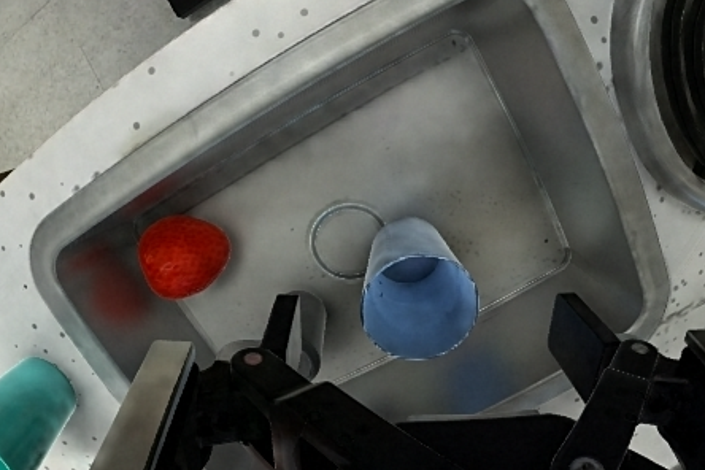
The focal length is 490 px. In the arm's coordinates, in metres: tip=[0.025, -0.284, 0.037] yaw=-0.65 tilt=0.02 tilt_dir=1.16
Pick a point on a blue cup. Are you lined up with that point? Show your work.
Blue cup: at (405, 283)
Going straight down, the gripper lands at: (404, 228)
Offset right in the image ~ 0.002 m
Offset up in the image ~ -0.031 m
Image right, in the arm's axes = (cos(yaw), sin(yaw)) = (cos(-0.65), sin(-0.65)) = (0.796, -0.605)
Image up, in the arm's axes = (-sin(yaw), cos(yaw)) = (0.605, 0.796)
Move = offset right * image right + offset up * image up = 0.002 * (0.796, -0.605) + (-0.031) * (0.605, 0.796) = (-0.017, -0.026) m
Goal = tip + move = (0.025, -0.284) + (-0.017, -0.026) = (0.008, -0.310) m
Length of the move = sqrt((-0.017)**2 + (-0.026)**2) = 0.031 m
Lined up (within 0.02 m)? 0.031 >= 0.02, so no
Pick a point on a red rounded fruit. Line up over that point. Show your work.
Red rounded fruit: at (183, 246)
Going straight down, the gripper lands at: (404, 228)
Offset right in the image ~ -0.105 m
Offset up in the image ~ -0.002 m
Image right, in the arm's axes = (cos(yaw), sin(yaw)) = (cos(-0.65), sin(-0.65)) = (0.796, -0.605)
Image up, in the arm's axes = (-sin(yaw), cos(yaw)) = (0.605, 0.796)
Move = offset right * image right + offset up * image up = -0.105 * (0.796, -0.605) + (-0.002) * (0.605, 0.796) = (-0.085, 0.062) m
Goal = tip + move = (0.025, -0.284) + (-0.085, 0.062) = (-0.060, -0.222) m
Length of the move = sqrt((-0.085)**2 + 0.062**2) = 0.105 m
Lined up before the move (within 0.02 m)? 0.105 >= 0.02, so no
